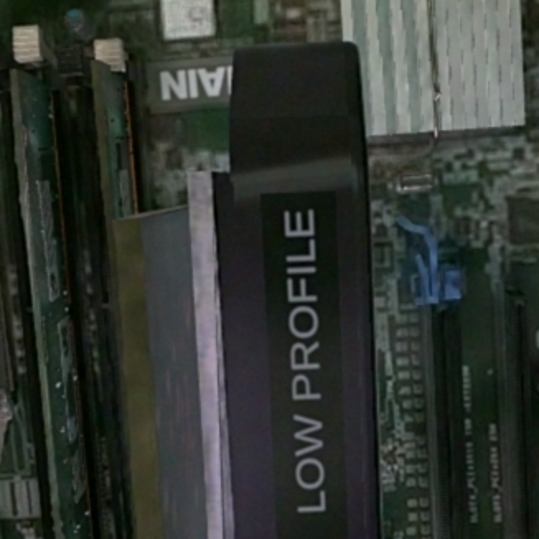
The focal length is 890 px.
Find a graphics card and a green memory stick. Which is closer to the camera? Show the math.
Graphics card: at (205, 300), depth ≈ 5.7 cm
Green memory stick: at (46, 318), depth ≈ 21.6 cm
Comparison: 5.7 < 21.6
Closer to the camera: graphics card
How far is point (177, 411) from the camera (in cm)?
6.5
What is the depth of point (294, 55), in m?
0.062
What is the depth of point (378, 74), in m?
0.224
